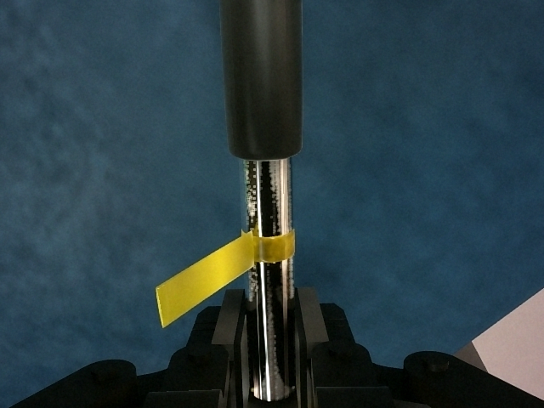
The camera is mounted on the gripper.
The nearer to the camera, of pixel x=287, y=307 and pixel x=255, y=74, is pixel x=255, y=74.
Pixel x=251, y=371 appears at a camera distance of 13.9 centimeters.
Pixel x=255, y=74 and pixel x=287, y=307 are 5.7 centimeters apart.
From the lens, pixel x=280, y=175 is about 12.0 centimeters away.
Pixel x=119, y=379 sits 10.3 centimeters from the camera.
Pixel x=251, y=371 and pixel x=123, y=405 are 4.4 centimeters apart.
